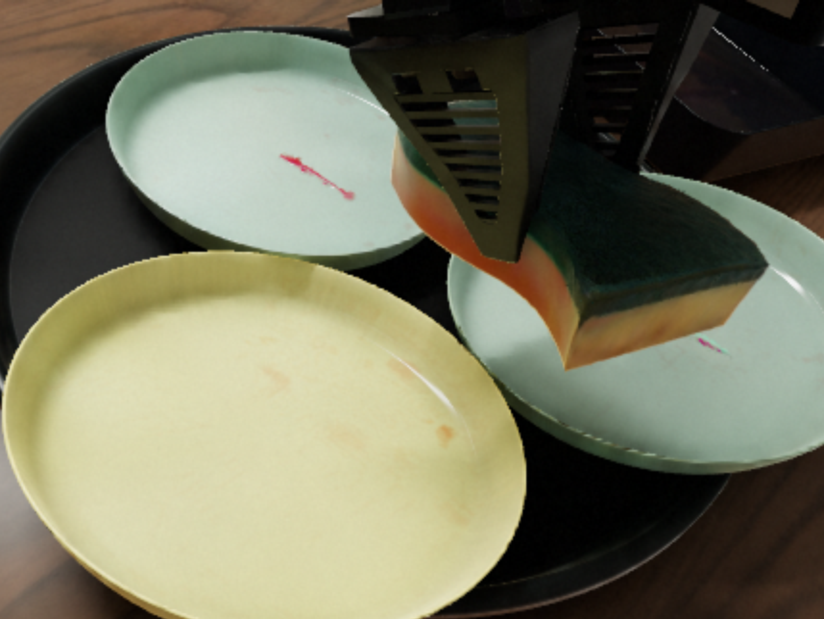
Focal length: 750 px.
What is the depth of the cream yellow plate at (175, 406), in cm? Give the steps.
Real size ≈ 18.3 cm
Edge pixels: (9, 365), (514, 533)
Apparent size = √((514 - 9)² + (533 - 365)²) = 532 px
Depth = focal length · real size / apparent size = 750 · 18.3 / 532 = 25.8 cm
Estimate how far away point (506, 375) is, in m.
0.330
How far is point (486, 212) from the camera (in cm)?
24.4
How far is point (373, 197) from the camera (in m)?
0.391
